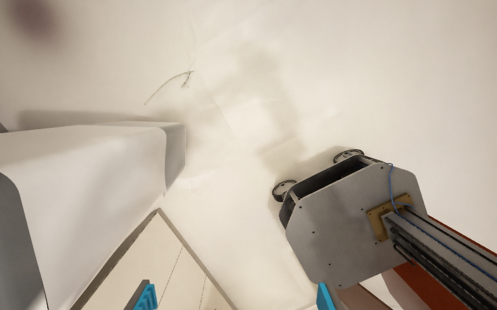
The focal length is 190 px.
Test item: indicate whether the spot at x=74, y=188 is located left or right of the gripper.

left

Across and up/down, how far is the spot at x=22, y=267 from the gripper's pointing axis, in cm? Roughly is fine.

left: 30 / down: 11

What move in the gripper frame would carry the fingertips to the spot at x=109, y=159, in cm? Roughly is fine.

left: 30 / down: 2 / forward: 32

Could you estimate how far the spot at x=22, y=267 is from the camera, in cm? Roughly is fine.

26

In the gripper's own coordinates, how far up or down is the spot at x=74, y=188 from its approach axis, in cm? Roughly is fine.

down: 4

